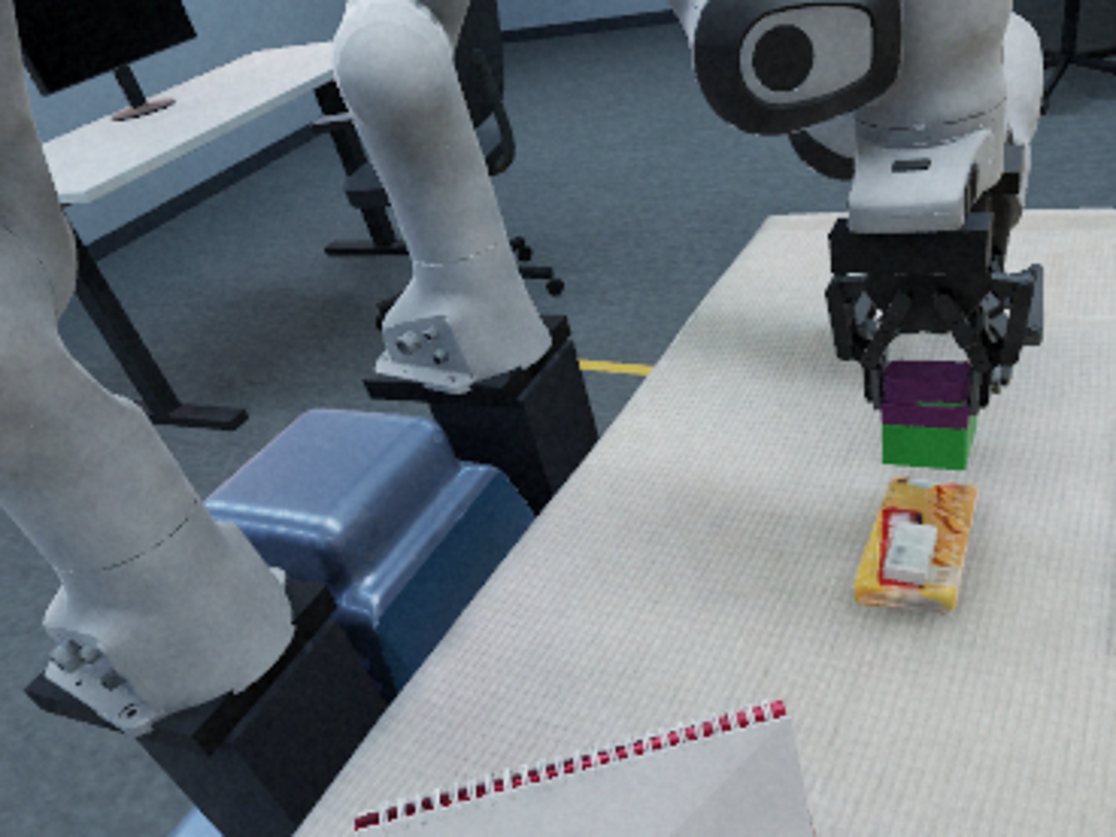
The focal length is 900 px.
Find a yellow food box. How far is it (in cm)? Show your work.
Pixel: (899, 504)
Endpoints: (871, 536), (963, 555)
Apparent size = sqrt((963 - 871)**2 + (555 - 536)**2) = 94 px
True size ~ 7.3 cm
Distance from the camera = focal length * true size / apparent size = 900 * 7.3 / 94 = 69.9 cm
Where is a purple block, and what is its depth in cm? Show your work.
Pixel: (899, 380)
Endpoints: (882, 395), (970, 395)
Apparent size = 970 - 882 = 88 px
True size ~ 6.2 cm
Distance from the camera = focal length * true size / apparent size = 900 * 6.2 / 88 = 63.4 cm
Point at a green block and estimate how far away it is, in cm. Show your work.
Pixel: (944, 447)
Endpoints: (882, 442), (972, 442)
Apparent size = 972 - 882 = 90 px
True size ~ 6.6 cm
Distance from the camera = focal length * true size / apparent size = 900 * 6.6 / 90 = 66.0 cm
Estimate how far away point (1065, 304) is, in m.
0.99
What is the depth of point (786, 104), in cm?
49.1
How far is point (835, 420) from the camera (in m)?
0.90
